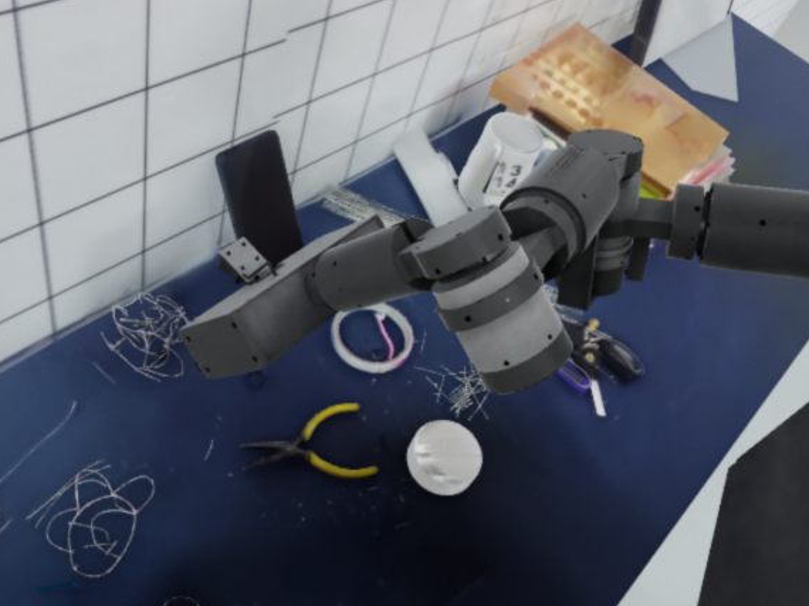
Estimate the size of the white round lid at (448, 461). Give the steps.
Physical size ≈ 7.0 cm
Edges: (418, 431), (470, 483)
Apparent size = √((470 - 418)² + (483 - 431)²) = 74 px
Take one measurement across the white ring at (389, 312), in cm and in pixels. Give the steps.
Physical size ≈ 9.1 cm
Edges: (333, 347), (412, 331)
Apparent size = √((412 - 333)² + (347 - 331)²) = 81 px
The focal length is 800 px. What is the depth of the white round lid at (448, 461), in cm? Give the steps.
Distance = focal length · physical size / apparent size = 800 · 7.0 / 74 = 75.7 cm
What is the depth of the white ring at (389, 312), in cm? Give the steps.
Distance = focal length · physical size / apparent size = 800 · 9.1 / 81 = 89.9 cm
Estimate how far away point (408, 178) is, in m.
1.041
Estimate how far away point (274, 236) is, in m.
0.856
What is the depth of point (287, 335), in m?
0.551
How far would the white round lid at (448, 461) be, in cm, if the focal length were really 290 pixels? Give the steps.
Distance = focal length · physical size / apparent size = 290 · 7.0 / 74 = 27.4 cm
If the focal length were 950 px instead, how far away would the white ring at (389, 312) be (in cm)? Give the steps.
Distance = focal length · physical size / apparent size = 950 · 9.1 / 81 = 106.7 cm
